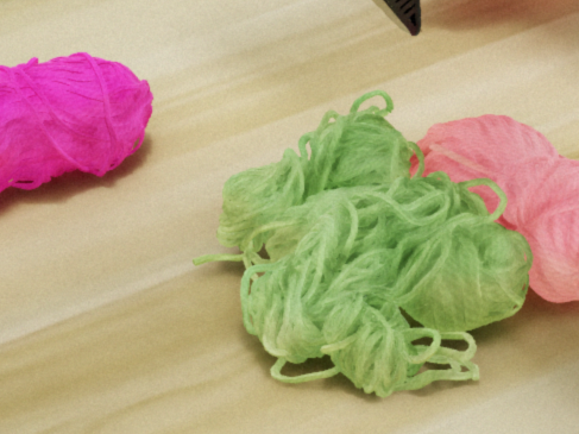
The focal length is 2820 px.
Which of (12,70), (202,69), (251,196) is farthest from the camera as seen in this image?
(202,69)

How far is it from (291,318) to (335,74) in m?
0.226

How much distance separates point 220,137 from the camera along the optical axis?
1112 mm

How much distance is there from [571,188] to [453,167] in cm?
5.4

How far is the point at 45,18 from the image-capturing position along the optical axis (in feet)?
4.020

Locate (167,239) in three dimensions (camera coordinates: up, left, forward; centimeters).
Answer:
(-0.8, 4.5, 104.1)

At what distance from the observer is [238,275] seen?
1014 mm

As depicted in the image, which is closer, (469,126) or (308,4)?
(469,126)

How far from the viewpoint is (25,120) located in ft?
3.492

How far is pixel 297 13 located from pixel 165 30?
2.25 inches

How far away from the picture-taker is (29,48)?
1199mm

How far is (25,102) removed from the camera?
106.7 centimetres

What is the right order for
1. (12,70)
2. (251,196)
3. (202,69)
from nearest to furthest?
(251,196) < (12,70) < (202,69)

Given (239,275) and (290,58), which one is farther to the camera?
(290,58)

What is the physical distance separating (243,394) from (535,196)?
123 mm

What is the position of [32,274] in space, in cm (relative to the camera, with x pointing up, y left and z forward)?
(-2.1, 9.3, 102.6)

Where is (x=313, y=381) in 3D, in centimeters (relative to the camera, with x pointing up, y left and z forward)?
(-5.5, -0.8, 94.7)

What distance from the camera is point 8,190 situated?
3.559ft

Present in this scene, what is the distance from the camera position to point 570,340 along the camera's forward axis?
0.957 meters

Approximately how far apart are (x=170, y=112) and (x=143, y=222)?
0.092 m

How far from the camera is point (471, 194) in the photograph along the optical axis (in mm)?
981

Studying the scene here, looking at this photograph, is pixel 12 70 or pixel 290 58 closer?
pixel 12 70

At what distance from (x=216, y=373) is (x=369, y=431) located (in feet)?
0.214
